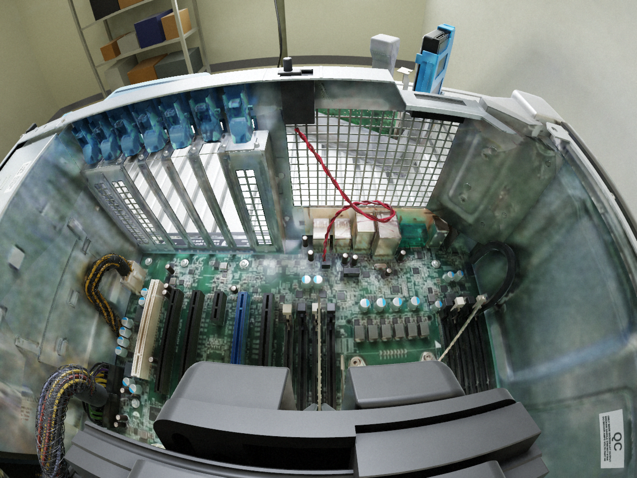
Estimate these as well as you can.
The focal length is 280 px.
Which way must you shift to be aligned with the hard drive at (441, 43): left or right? Right, that's it.
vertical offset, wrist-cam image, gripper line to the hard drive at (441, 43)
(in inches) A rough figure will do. Offset is 11 inches up.
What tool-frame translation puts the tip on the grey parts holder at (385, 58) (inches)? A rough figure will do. 3 inches to the right, 10 inches up and 8 inches forward, relative to the hand.
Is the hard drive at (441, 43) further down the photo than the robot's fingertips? No.
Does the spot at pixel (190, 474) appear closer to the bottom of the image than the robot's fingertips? Yes.
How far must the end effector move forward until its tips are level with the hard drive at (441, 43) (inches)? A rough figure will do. About 8 inches.
